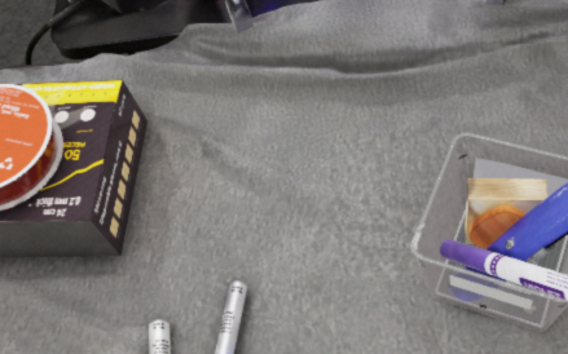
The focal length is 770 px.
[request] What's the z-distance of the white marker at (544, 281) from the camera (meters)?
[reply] 0.445
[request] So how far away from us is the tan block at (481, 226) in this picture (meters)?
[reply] 0.519
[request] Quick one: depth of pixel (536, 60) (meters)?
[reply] 0.635
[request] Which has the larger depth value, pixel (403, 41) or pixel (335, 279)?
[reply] pixel (403, 41)
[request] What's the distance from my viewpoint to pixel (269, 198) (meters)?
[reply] 0.601
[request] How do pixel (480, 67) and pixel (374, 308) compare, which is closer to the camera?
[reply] pixel (374, 308)
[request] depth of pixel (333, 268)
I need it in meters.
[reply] 0.560
